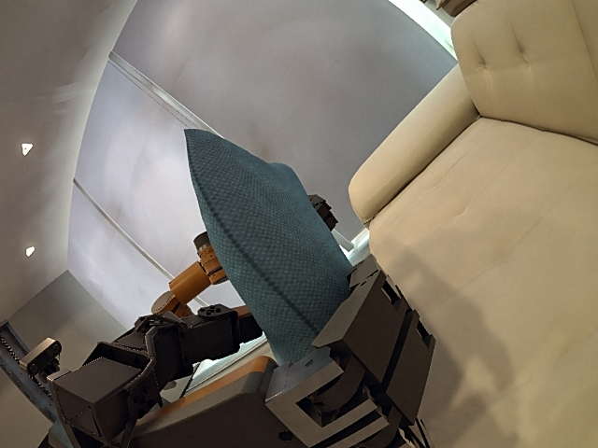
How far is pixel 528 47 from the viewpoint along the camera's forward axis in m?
0.285

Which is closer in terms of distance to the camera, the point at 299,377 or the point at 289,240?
the point at 299,377

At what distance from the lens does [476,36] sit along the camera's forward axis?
18.19 inches

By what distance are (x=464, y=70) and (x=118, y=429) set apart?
3.311 feet

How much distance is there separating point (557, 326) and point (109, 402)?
0.385 metres

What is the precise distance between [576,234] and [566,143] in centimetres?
24.4

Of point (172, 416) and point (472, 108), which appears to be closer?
point (172, 416)

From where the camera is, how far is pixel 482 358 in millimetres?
240

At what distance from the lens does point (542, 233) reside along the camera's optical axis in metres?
0.272

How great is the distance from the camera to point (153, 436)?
7.2cm

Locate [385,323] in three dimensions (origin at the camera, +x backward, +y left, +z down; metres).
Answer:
(-0.104, -0.037, 0.043)

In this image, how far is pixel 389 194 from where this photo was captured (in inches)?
36.52

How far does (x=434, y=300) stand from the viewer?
0.401 meters

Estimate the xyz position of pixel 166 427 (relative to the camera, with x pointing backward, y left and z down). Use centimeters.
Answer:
(-7.3, 5.2, 8.1)

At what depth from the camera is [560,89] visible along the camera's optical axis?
0.258m

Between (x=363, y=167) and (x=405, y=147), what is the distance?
21.1 centimetres

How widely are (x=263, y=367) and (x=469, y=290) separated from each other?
37.8 centimetres

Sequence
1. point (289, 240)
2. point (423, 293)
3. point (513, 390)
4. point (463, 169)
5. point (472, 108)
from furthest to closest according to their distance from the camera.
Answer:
point (472, 108) > point (463, 169) > point (423, 293) > point (513, 390) > point (289, 240)

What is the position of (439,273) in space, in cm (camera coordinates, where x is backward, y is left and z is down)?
(-43.4, -25.9, 9.0)

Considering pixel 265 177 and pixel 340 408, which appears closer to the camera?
pixel 340 408

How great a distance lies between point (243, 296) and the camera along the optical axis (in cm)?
15.4

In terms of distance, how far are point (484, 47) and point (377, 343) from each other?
0.755 metres

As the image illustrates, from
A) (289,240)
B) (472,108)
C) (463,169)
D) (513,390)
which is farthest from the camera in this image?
(472,108)
